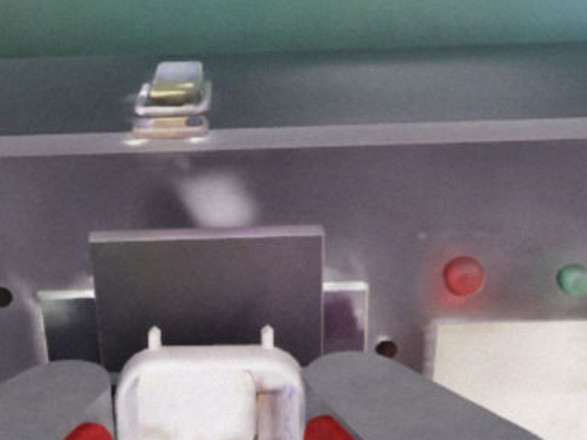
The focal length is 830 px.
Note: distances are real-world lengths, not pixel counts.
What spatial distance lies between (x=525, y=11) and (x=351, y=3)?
0.053 m

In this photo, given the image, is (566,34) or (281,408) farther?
(566,34)

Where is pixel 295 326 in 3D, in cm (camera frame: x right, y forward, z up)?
(0.0, 19.3, -2.4)

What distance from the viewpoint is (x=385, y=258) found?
194 millimetres

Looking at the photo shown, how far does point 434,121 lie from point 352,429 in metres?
0.081

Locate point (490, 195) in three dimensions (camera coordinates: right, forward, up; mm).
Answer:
(44, 189, 6)

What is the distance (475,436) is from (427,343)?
0.214ft

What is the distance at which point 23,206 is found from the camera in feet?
0.598

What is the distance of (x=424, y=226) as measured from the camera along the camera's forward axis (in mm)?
191

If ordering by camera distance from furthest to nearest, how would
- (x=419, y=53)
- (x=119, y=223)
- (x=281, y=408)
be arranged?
(x=419, y=53), (x=119, y=223), (x=281, y=408)

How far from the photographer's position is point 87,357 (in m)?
0.198

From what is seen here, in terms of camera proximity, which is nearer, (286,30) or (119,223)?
(119,223)

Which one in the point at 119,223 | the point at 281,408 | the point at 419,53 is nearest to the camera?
the point at 281,408

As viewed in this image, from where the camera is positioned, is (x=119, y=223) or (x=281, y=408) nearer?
(x=281, y=408)

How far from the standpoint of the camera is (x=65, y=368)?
0.161 metres

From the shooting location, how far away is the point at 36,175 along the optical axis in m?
0.179

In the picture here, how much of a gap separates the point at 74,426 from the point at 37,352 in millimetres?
60

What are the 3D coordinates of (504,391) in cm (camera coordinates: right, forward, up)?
(5.2, 21.3, -4.2)

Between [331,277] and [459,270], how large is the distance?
2.9 centimetres

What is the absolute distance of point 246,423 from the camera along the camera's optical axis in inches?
6.50

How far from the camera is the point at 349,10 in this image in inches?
9.88

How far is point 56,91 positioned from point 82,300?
60mm

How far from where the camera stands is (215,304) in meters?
0.189
